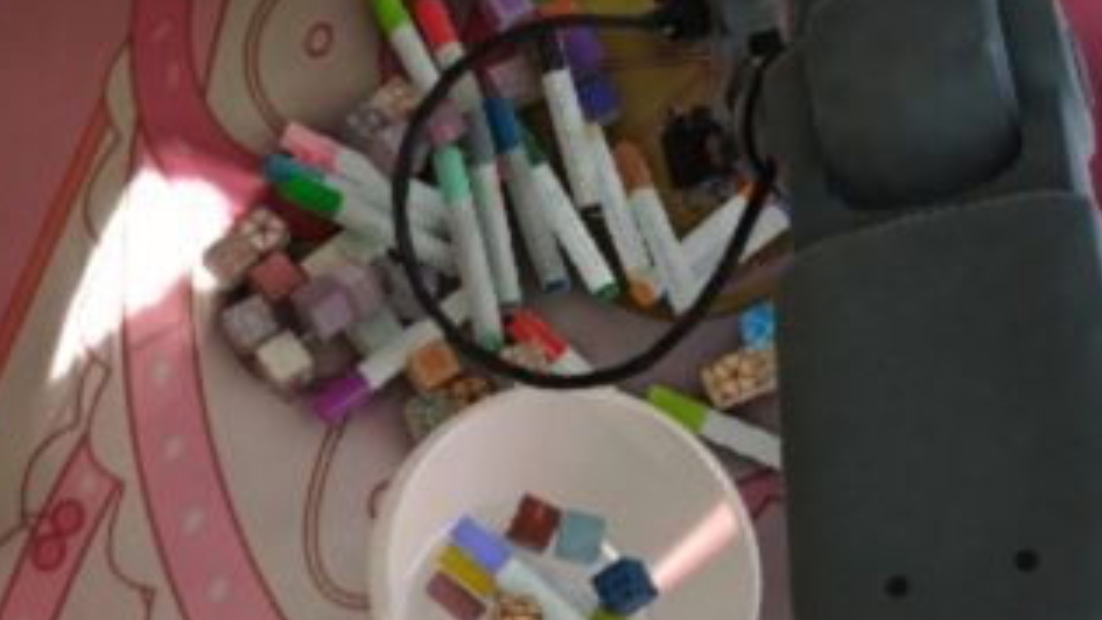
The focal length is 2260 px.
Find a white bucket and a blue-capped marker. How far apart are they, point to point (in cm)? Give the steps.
White bucket: pixel (509, 446), depth ≈ 102.3 cm
Blue-capped marker: pixel (554, 264), depth ≈ 112.0 cm
Gap in the image plane ≈ 8.3 cm
Depth gap = 112.0 - 102.3 = 9.7 cm
Straight-line distance = √(gap in the image plane² + depth gap²) = √(8.3² + 9.7²) = 12.8 cm
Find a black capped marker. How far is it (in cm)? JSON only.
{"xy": [557, 78], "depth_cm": 114.0}
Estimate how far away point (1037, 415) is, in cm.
58.2
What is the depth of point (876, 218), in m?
0.674
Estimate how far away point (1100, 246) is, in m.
0.620
